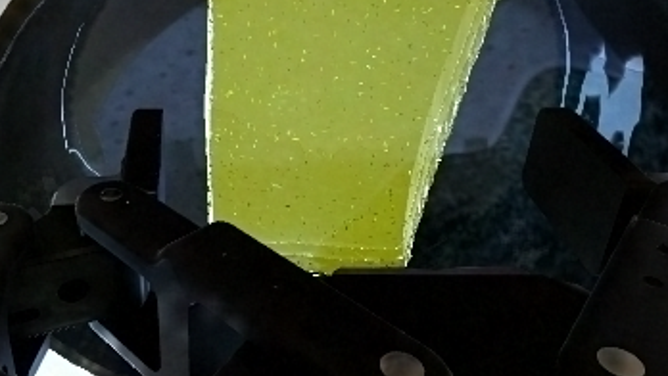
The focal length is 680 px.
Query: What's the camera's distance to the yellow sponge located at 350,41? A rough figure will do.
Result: approximately 0.17 metres
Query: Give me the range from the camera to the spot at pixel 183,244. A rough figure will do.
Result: approximately 0.09 metres
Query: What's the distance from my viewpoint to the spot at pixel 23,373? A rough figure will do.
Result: approximately 0.10 metres
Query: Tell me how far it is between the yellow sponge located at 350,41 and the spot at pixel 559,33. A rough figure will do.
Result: approximately 0.06 metres
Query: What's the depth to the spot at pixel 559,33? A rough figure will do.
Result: approximately 0.20 metres
